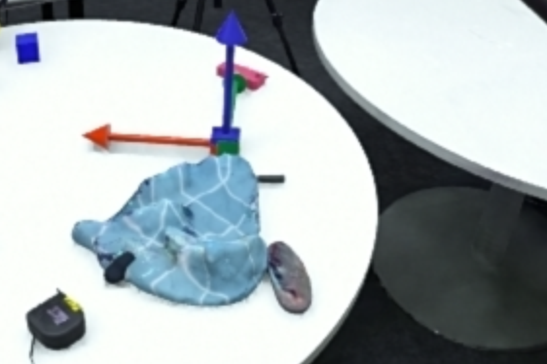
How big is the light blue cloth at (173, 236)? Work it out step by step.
Physical size ~ 26.1 cm
Opposite edges: (89, 249), (260, 224)
Size in the image = sqrt((260 - 89)**2 + (249 - 224)**2) = 173 px
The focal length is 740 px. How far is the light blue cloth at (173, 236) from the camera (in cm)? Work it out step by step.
Depth = focal length * physical size / size in the image = 740 * 26.1 / 173 = 111.6 cm
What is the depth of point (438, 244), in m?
2.239
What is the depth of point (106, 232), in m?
1.084
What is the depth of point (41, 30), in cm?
162.4
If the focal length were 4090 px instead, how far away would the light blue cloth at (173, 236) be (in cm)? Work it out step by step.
Depth = focal length * physical size / size in the image = 4090 * 26.1 / 173 = 617.0 cm
